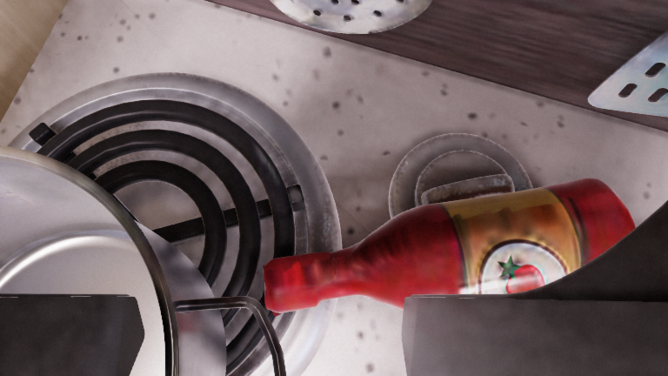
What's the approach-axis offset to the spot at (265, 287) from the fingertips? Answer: 0.038 m.
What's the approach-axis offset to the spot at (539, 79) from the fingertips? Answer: 0.108 m.
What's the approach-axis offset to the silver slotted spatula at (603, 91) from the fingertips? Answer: 0.079 m.
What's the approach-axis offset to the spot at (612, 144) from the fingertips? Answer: 0.099 m.
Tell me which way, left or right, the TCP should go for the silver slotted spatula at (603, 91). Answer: Right.
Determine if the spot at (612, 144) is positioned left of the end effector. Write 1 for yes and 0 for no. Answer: 0
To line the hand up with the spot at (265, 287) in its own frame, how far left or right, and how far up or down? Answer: Left by 0.007 m / down by 0.026 m.
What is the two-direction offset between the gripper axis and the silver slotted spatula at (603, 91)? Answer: Right by 0.100 m / up by 0.021 m.
